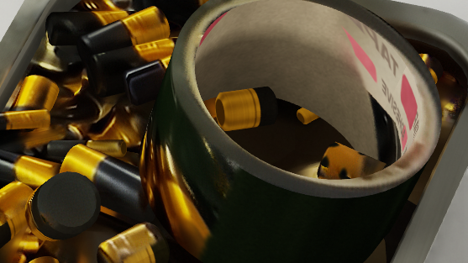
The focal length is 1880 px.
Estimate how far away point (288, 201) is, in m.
0.60
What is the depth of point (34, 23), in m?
0.73
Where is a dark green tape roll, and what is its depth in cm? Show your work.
Pixel: (286, 35)
Opposite edges: (159, 89), (417, 180)
Apparent size = √((417 − 159)² + (180 − 89)²) = 274 px
Physical size ≈ 8.9 cm
Depth = focal length × physical size / apparent size = 1880 × 8.9 / 274 = 61.1 cm
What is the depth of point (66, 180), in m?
0.63
